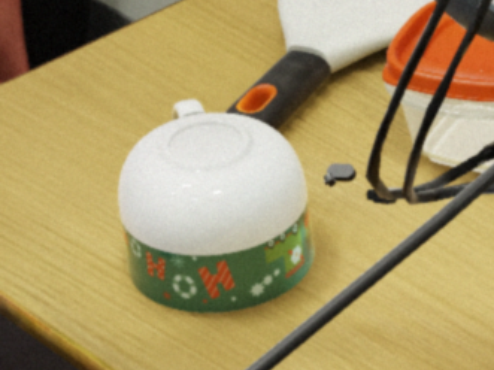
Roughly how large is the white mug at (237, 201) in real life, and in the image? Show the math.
True span: about 11.6 cm
Edges: (120, 217), (307, 192)
Span in the image = sqrt((307 - 120)^2 + (217 - 192)^2) = 189 px
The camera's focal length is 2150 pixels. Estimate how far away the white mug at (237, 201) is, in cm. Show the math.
Distance = focal length * true span / span in the image = 2150 * 11.6 / 189 = 132.0 cm
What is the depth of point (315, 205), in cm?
142.8
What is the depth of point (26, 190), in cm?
145.5
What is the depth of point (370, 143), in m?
1.484
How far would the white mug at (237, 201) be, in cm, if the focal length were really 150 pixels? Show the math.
Distance = focal length * true span / span in the image = 150 * 11.6 / 189 = 9.2 cm
